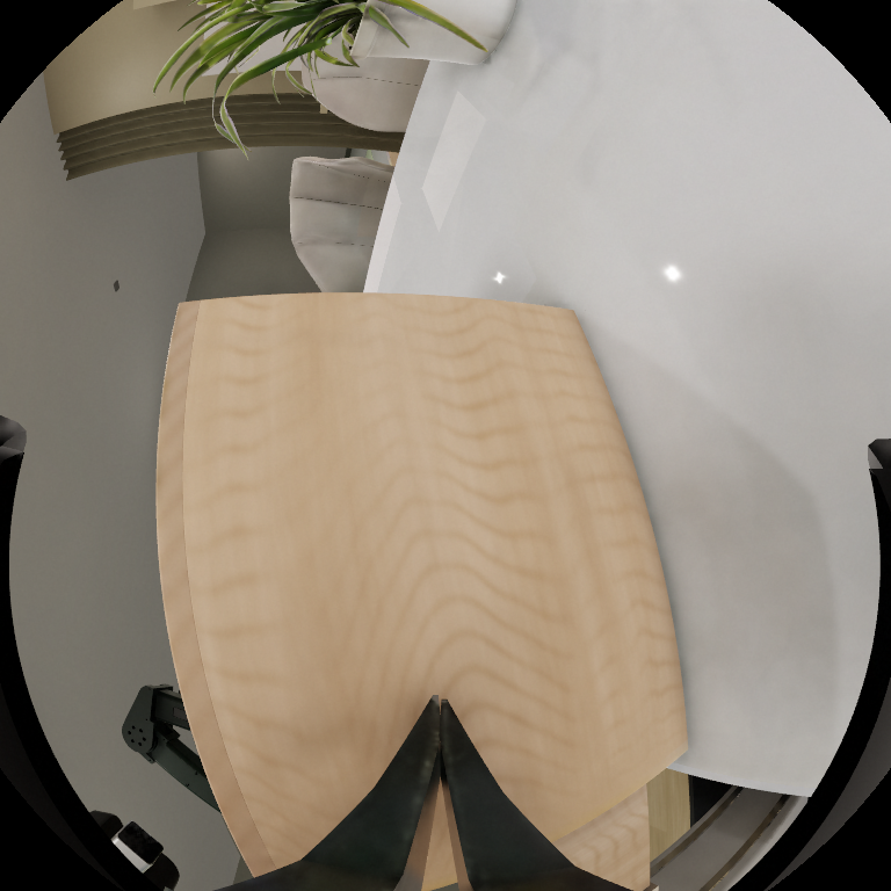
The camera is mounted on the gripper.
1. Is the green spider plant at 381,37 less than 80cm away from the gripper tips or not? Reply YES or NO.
YES
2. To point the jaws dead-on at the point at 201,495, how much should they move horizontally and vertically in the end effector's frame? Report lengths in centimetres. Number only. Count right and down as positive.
-8.2, -5.2
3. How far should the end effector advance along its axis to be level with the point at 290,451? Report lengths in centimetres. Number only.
5.0
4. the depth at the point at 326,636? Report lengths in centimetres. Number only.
10.7
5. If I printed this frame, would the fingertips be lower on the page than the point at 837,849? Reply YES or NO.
NO
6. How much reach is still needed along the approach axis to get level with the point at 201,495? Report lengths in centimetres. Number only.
3.1
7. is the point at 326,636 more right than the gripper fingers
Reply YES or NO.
NO
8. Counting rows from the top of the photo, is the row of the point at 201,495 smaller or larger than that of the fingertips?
smaller
